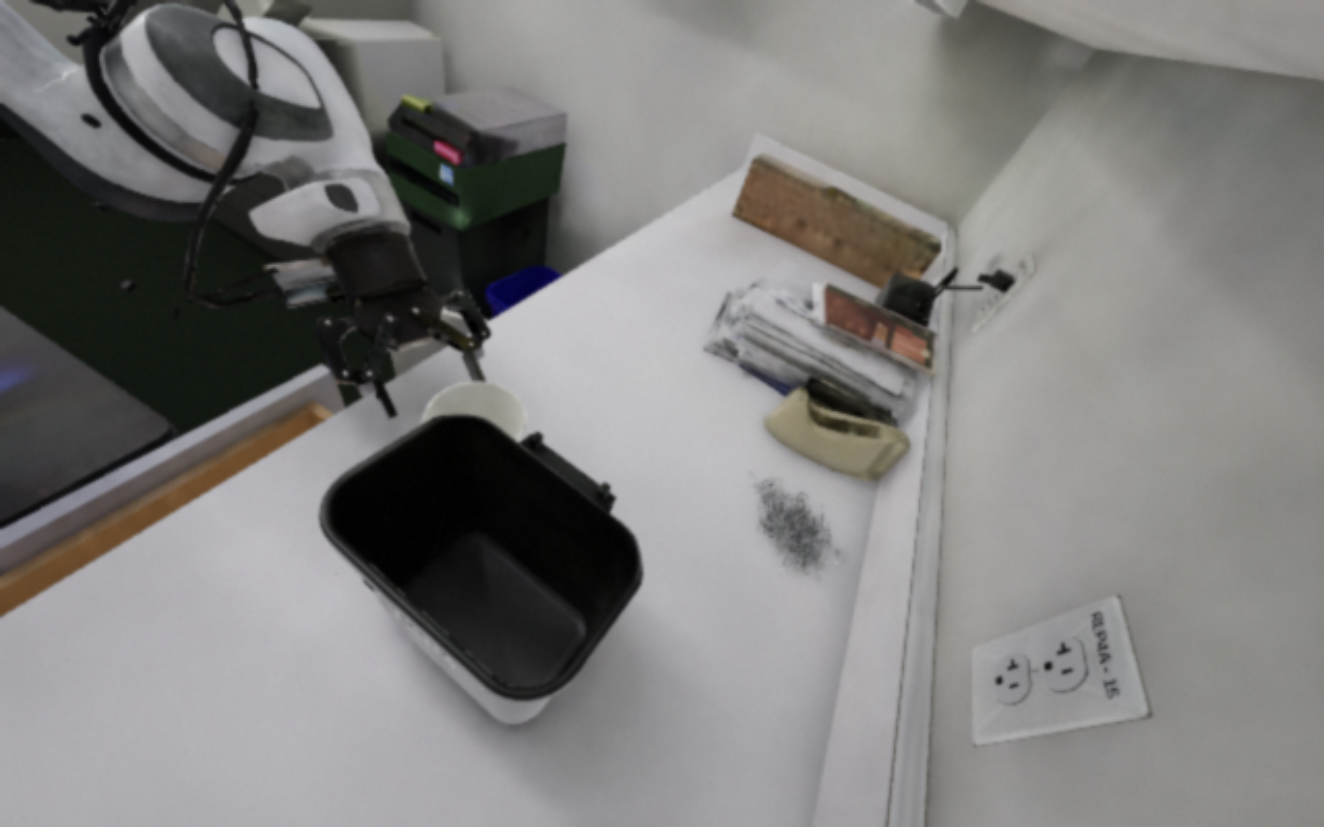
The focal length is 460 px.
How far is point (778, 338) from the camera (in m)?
0.704
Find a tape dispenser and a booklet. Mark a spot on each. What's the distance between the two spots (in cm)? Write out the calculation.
Tape dispenser: at (880, 460), depth ≈ 62.4 cm
Booklet: at (909, 335), depth ≈ 74.3 cm
Offset across the image ≈ 21.6 cm
Depth offset = 74.3 − 62.4 = 11.9 cm
Straight-line distance = √(offset across the image² + depth offset²) = √(21.6² + 11.9²) = 24.7 cm
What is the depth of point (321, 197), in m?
0.361
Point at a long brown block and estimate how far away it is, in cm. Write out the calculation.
Pixel: (849, 249)
Edges: (745, 182), (925, 270)
Size in pixels = √((925 − 745)² + (270 − 182)²) = 200 px
Physical size ≈ 45.8 cm
Depth = focal length × physical size / size in pixels = 460 × 45.8 / 200 = 105.3 cm
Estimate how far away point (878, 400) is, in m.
0.705
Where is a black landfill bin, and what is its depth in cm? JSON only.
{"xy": [534, 559], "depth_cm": 43.2}
